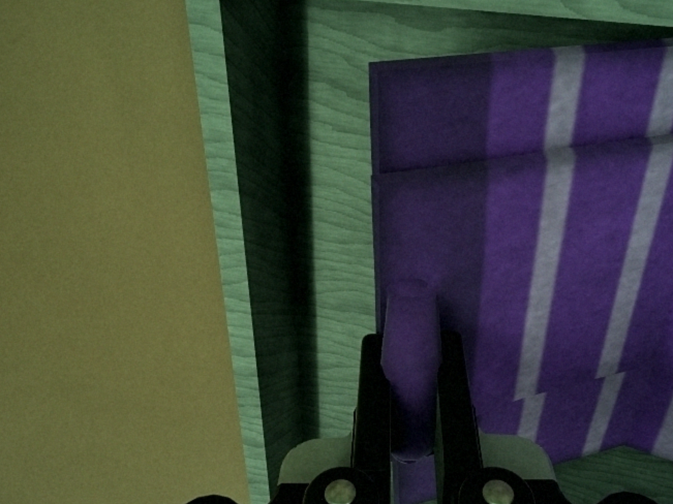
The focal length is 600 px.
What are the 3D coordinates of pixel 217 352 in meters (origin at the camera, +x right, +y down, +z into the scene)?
(-0.047, 0.040, 0.246)

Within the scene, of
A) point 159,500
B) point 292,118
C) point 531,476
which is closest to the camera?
point 531,476

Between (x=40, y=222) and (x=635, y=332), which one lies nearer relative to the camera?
(x=635, y=332)

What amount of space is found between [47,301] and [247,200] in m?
0.139

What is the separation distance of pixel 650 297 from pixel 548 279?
3.6cm

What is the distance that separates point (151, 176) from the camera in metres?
0.209

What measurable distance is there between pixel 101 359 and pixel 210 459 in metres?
0.068

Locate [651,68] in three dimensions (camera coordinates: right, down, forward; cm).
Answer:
(6.7, -3.9, 12.1)

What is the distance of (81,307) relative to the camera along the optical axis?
0.832 feet

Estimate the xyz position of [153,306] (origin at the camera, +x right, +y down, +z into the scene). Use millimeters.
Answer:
(-71, 21, 242)

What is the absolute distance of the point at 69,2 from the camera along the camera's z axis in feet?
0.601

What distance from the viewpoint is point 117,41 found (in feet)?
0.609

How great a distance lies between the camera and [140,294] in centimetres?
24.1

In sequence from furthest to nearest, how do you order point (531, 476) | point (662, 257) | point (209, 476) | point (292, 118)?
point (209, 476) → point (292, 118) → point (662, 257) → point (531, 476)

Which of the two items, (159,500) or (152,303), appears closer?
(152,303)

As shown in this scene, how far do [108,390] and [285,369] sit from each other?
10.6 centimetres

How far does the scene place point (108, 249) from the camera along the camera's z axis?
0.232 metres

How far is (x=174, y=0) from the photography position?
17.4 centimetres

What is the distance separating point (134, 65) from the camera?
0.188 meters

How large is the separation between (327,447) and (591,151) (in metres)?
0.082

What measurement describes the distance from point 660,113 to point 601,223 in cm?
2.8

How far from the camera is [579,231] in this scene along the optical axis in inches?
5.28

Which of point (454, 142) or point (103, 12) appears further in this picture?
point (103, 12)
